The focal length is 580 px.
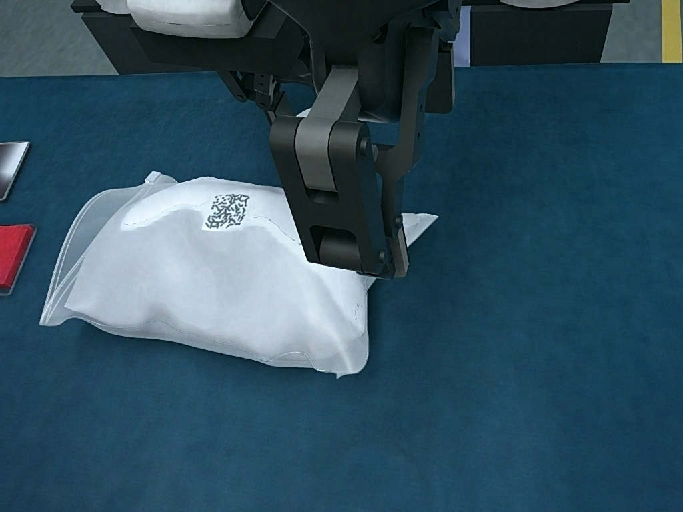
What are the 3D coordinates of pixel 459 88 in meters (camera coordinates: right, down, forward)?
(0.115, -0.163, 0.561)

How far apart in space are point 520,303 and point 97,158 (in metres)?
0.45

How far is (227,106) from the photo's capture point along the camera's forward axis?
2.007ft

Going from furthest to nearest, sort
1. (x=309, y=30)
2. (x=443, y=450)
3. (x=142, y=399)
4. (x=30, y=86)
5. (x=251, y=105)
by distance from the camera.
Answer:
(x=30, y=86), (x=251, y=105), (x=142, y=399), (x=443, y=450), (x=309, y=30)

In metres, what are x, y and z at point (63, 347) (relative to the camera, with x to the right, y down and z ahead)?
(-0.239, 0.079, 0.497)

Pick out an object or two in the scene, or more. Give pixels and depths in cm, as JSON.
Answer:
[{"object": "white zip bag", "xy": [121, 266], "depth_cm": 43.8}]

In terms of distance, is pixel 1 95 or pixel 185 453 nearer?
pixel 185 453

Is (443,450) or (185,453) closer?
(443,450)

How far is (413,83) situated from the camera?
0.18m

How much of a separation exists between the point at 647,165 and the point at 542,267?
0.431ft

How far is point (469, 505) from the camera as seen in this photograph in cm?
37.5

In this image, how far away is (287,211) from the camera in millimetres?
418

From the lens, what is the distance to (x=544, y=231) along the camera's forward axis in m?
0.47

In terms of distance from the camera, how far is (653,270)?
0.43 meters

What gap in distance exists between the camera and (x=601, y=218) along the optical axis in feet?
1.51

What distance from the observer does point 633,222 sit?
17.86 inches

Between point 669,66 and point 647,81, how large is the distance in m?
0.03

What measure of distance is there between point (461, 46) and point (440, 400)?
0.87 m
